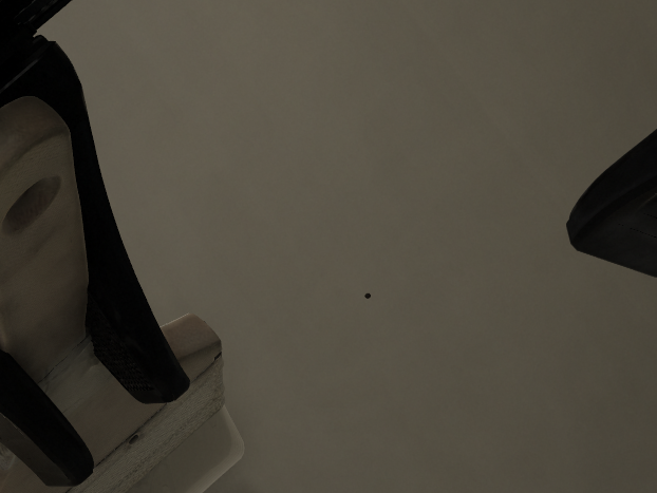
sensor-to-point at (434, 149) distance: 1.07 metres
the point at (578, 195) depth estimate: 1.06 metres
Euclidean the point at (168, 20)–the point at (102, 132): 0.04 metres
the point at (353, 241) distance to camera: 1.05 metres
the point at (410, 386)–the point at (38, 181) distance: 0.24 metres
